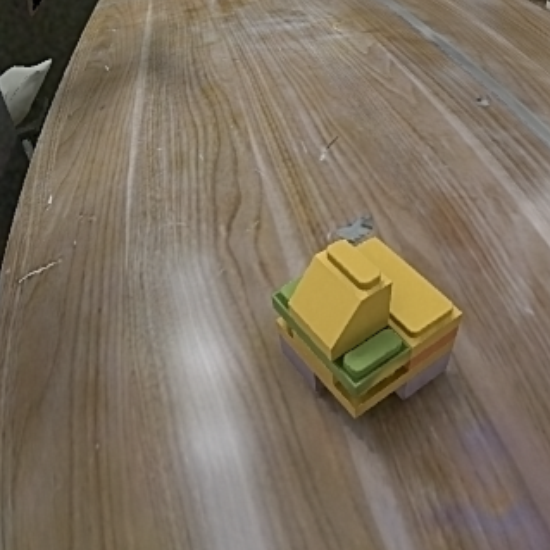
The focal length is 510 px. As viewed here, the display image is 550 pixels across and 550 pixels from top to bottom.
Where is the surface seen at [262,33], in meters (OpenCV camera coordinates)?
(-0.028, -0.312, 0.613)

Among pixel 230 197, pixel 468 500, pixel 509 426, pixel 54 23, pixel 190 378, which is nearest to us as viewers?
pixel 468 500

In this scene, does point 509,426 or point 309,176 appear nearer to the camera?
point 509,426

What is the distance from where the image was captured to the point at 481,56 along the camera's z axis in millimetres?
532

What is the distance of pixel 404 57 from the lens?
0.529m

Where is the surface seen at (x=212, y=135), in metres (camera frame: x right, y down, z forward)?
(-0.058, -0.124, 0.441)

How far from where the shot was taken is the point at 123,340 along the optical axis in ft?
0.972

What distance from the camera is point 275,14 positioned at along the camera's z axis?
0.666m

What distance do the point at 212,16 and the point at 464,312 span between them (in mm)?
615

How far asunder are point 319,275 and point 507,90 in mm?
389

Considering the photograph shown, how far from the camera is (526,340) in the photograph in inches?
10.26

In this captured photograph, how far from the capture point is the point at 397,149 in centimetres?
39.9

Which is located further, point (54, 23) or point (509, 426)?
point (54, 23)

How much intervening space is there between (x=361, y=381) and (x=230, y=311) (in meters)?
0.118

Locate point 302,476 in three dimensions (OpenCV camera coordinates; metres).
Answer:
(0.011, 0.095, 0.226)

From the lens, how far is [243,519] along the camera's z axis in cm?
21.5

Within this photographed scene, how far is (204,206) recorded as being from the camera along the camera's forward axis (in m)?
0.372

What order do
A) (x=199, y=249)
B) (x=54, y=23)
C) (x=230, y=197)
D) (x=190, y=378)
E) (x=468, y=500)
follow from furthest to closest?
(x=54, y=23) > (x=230, y=197) > (x=199, y=249) > (x=190, y=378) > (x=468, y=500)

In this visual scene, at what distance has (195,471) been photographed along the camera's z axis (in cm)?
23.5

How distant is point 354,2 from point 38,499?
73.1 cm

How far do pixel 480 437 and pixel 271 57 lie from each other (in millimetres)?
476

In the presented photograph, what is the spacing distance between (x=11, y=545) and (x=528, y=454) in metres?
0.274
